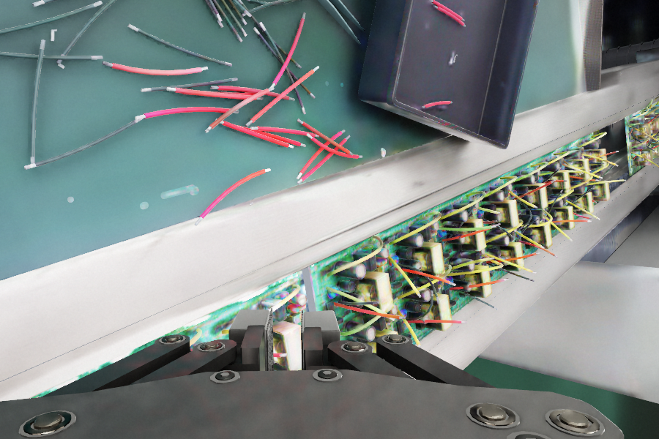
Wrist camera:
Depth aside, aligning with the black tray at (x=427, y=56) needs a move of 3in to the right and 5in up.
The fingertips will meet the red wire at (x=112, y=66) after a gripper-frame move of 3in to the left, 3in up and 3in forward.
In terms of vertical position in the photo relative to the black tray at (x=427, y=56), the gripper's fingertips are further down.
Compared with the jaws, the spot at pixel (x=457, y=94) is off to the right.
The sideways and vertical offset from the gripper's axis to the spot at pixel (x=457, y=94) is 5in to the right and 4in up.
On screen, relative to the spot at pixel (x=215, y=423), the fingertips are higher.
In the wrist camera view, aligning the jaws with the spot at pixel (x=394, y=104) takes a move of 2in to the right and 3in up.
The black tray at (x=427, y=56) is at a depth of 13in.
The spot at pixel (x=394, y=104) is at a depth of 11in.
